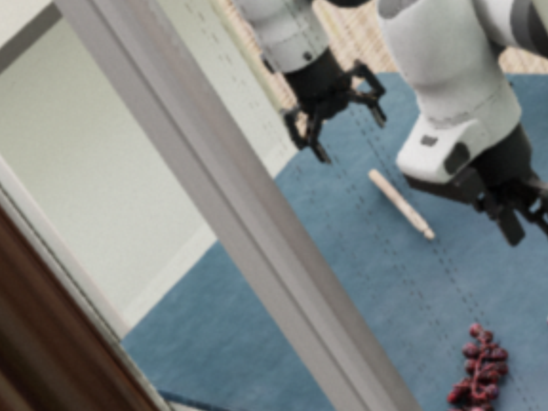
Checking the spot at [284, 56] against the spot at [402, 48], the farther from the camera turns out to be the spot at [284, 56].
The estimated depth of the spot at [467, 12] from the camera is four feet.
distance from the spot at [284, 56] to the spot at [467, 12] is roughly two feet
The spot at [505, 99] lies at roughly four feet from the camera.
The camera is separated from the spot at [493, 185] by five feet.
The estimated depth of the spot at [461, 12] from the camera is four feet.
